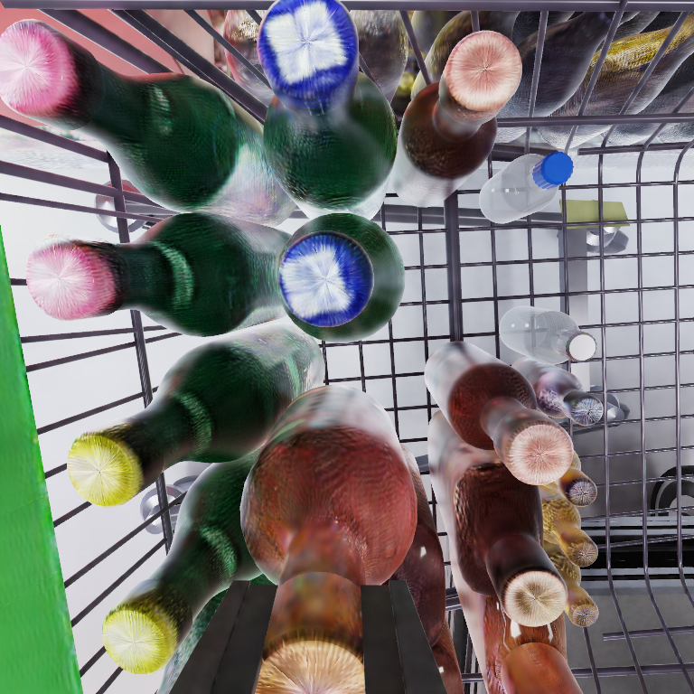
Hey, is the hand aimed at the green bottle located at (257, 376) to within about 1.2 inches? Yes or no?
No
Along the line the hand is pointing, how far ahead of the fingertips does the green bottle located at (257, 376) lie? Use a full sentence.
Ignoring sideways offset, the green bottle located at (257, 376) is ahead of the fingertips along the approach axis by 12.2 centimeters.
